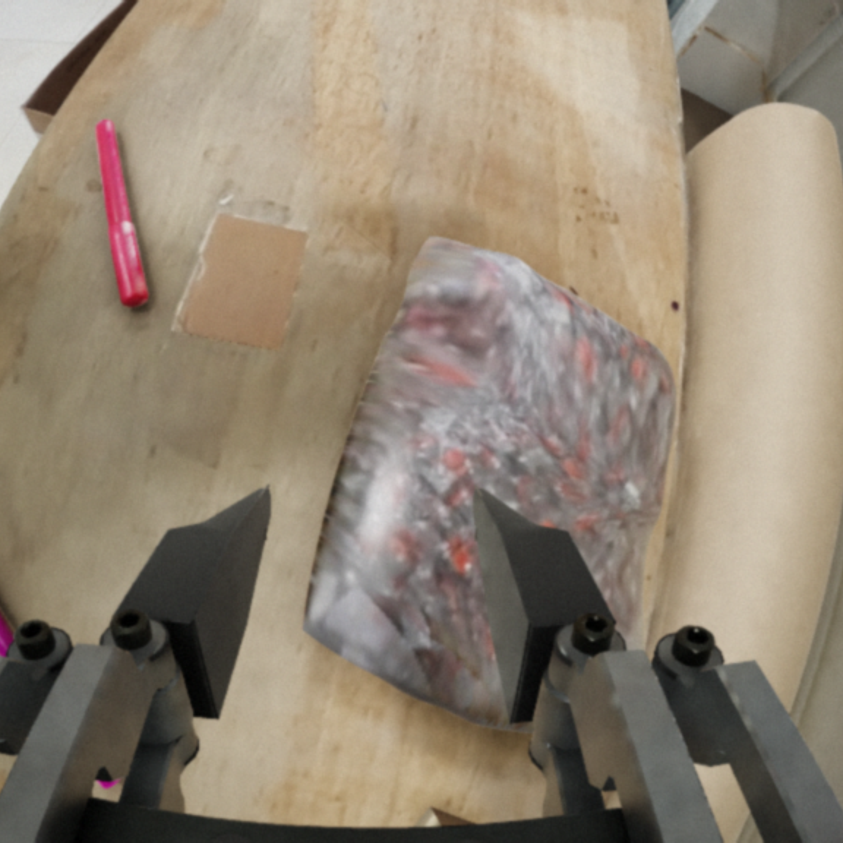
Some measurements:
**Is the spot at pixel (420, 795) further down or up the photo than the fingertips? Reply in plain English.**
In the photo, the spot at pixel (420, 795) appears further down.

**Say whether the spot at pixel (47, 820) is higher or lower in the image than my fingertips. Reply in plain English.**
The spot at pixel (47, 820) is lower in the image.

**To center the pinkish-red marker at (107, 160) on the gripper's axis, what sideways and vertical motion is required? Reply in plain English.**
The in-plane displacement between the gripper axis and the pinkish-red marker at (107, 160) amounts to 6.4 inches to the left and 4.3 inches up.

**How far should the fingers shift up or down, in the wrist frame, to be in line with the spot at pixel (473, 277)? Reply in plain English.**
The gripper's vertical error to the spot at pixel (473, 277), expressed in its own frame, is 1.3 inches up.

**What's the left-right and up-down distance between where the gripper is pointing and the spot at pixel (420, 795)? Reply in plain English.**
Lining up the fingers on the spot at pixel (420, 795) means moving them 0.9 inches to the right and 8.6 inches down.

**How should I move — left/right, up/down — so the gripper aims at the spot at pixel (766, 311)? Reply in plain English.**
To face the spot at pixel (766, 311) head-on, the hand should translate 9.7 inches to the right and 0.9 inches up.

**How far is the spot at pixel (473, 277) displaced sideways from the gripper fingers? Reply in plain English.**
The off-center distance of the spot at pixel (473, 277) from the gripper centerline is 1.9 inches to the right.

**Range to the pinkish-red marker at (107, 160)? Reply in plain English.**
The camera's distance to the pinkish-red marker at (107, 160) comes out to 11.8 inches.

